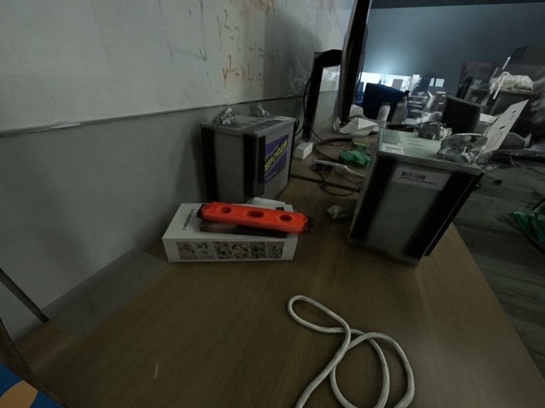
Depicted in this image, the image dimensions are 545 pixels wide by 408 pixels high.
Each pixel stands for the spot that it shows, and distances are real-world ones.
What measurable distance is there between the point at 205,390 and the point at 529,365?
16.17 inches

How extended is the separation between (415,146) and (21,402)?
0.54m

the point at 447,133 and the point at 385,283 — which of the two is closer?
the point at 385,283

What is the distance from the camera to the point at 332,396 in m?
0.22

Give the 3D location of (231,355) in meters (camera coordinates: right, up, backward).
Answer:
(-0.052, -0.190, -0.251)

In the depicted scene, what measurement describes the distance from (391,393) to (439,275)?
0.806 feet

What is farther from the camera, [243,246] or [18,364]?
[243,246]

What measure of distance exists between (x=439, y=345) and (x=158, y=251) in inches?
18.66

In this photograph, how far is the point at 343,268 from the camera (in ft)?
1.24

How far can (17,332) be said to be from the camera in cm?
26.8

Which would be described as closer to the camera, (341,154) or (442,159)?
(442,159)

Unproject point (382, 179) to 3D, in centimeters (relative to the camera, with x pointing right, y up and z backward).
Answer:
(18.7, 4.2, -34.1)

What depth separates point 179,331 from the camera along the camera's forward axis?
270 mm

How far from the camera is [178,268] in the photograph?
0.36 m

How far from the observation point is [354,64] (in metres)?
0.52

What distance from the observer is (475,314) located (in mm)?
317

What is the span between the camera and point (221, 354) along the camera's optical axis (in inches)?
9.90
